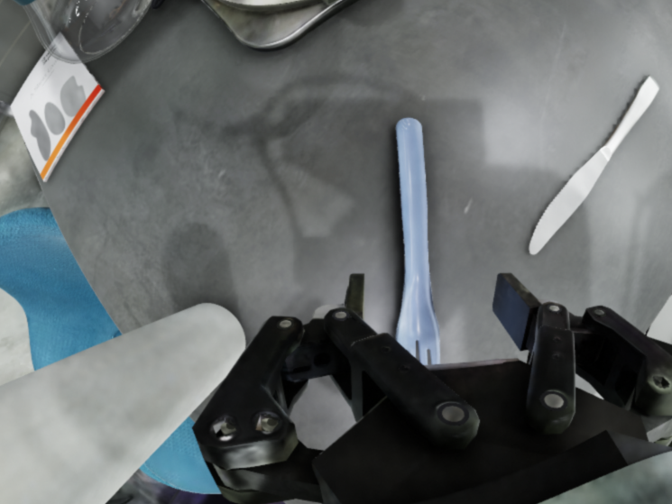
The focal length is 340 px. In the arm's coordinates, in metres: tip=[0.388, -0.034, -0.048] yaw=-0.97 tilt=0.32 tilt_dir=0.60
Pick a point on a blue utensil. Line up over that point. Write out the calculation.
Blue utensil: pixel (423, 320)
Going straight down, the gripper lands at: (417, 277)
Error right in the picture ≈ 0.004 m
Error up in the picture ≈ -0.027 m
Picture right, in the arm's axes = (cos(yaw), sin(yaw)) = (cos(-0.97), sin(-0.97)) = (0.565, -0.825)
Picture up, in the arm's axes = (-sin(yaw), cos(yaw)) = (0.825, 0.565)
Move = error right × picture right + error up × picture up = 0.004 × (0.565, -0.825) + (-0.027) × (0.825, 0.565) = (-0.020, -0.019) m
Goal = tip + move = (0.388, -0.034) + (-0.020, -0.019) = (0.368, -0.053) m
Length of the move = √((-0.020)² + (-0.019)²) = 0.028 m
Lined up to begin with (within 0.02 m)? 0.028 ≥ 0.02, so no
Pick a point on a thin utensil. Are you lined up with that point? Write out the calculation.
Thin utensil: pixel (590, 169)
Going straight down, the gripper lands at: (417, 277)
Error right in the picture ≈ 0.134 m
Error up in the picture ≈ 0.075 m
Picture right, in the arm's axes = (cos(yaw), sin(yaw)) = (cos(-0.97), sin(-0.97)) = (0.565, -0.825)
Picture up, in the arm's axes = (-sin(yaw), cos(yaw)) = (0.825, 0.565)
Move = error right × picture right + error up × picture up = 0.134 × (0.565, -0.825) + 0.075 × (0.825, 0.565) = (0.138, -0.068) m
Goal = tip + move = (0.388, -0.034) + (0.138, -0.068) = (0.526, -0.102) m
Length of the move = √(0.138² + (-0.068)²) = 0.154 m
Lined up (within 0.02 m)? 0.154 ≥ 0.02, so no
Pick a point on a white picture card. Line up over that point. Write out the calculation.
White picture card: pixel (52, 107)
Going straight down, the gripper lands at: (417, 277)
Error right in the picture ≈ -0.331 m
Error up in the picture ≈ 0.150 m
Picture right, in the arm's axes = (cos(yaw), sin(yaw)) = (cos(-0.97), sin(-0.97)) = (0.565, -0.825)
Picture up, in the arm's axes = (-sin(yaw), cos(yaw)) = (0.825, 0.565)
Move = error right × picture right + error up × picture up = -0.331 × (0.565, -0.825) + 0.150 × (0.825, 0.565) = (-0.063, 0.358) m
Goal = tip + move = (0.388, -0.034) + (-0.063, 0.358) = (0.325, 0.324) m
Length of the move = √((-0.063)² + 0.358²) = 0.364 m
Lined up to begin with (within 0.02 m)? 0.364 ≥ 0.02, so no
